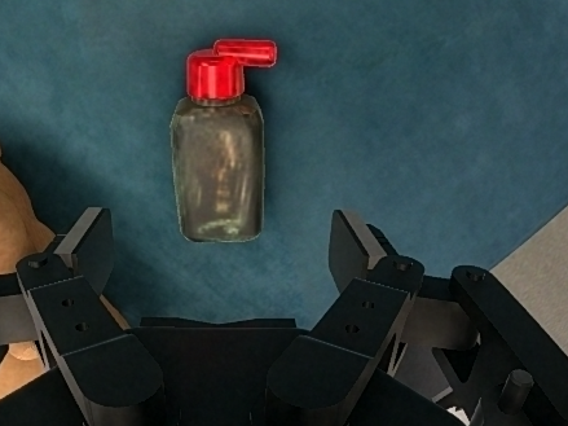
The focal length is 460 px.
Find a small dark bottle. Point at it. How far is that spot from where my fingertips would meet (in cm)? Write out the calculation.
Where the fingertips would meet: at (221, 233), depth ≈ 15.5 cm
Small dark bottle: at (225, 119), depth ≈ 21.2 cm
Ahead = object depth - fingertip depth = 21.2 - 15.5 = 5.7 cm
Right of the fingertips ≈ 0.0 cm
Down from the fingertips ≈ -5.2 cm
Total distance = sqrt(ahead^2 + right^2 + down^2) = sqrt(5.7^2 + 0.0^2 + (-5.2)^2) = 7.7 cm
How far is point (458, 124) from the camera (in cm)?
24.8
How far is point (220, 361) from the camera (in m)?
0.077
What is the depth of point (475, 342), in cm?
10.6
